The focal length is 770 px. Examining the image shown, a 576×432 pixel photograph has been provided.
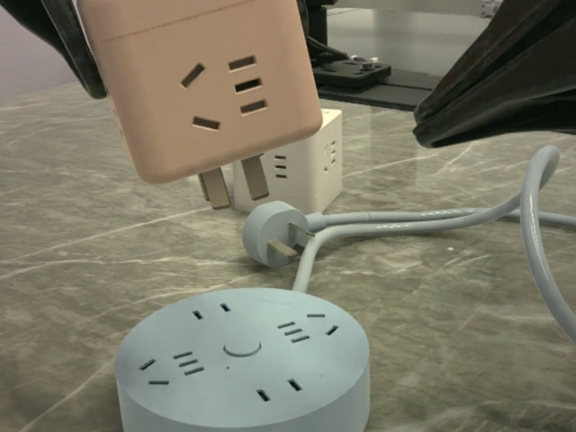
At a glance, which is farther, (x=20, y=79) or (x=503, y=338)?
(x=20, y=79)

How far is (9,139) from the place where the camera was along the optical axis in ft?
2.303

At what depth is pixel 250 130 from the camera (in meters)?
0.220

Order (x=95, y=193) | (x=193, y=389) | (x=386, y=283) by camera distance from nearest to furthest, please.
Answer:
(x=193, y=389) < (x=386, y=283) < (x=95, y=193)

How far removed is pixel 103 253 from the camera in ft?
1.526

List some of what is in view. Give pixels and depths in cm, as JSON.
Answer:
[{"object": "light blue plug", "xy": [282, 245], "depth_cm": 42.3}]

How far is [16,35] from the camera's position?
920mm

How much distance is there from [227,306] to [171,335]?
0.031m

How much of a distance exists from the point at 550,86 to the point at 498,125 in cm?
4.7

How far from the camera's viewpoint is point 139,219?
513 millimetres

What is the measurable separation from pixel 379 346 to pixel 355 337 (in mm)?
52

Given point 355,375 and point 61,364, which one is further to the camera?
point 61,364

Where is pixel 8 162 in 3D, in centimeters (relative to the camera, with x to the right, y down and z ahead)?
(-23.3, -4.5, 63.9)

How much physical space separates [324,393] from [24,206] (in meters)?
0.340

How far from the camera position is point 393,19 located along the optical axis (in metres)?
1.237

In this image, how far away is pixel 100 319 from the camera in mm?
391

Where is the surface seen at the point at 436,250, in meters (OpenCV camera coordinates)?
(0.086, 0.020, 0.451)

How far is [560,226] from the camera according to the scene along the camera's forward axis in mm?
477
